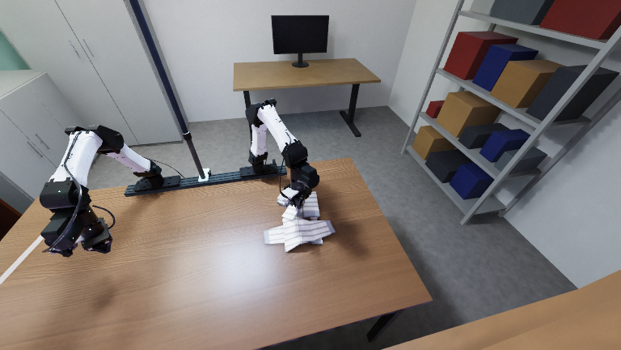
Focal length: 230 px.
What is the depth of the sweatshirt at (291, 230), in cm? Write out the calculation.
Physical span ~ 25.7 cm
Edges: (265, 244), (317, 218)
Span in the image = sqrt((317 - 265)**2 + (244 - 218)**2) = 58 px
Depth = focal length * physical span / span in the image = 230 * 25.7 / 58 = 101.9 cm
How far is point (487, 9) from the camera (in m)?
1.577
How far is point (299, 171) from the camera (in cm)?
83.5
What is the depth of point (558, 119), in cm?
133.6
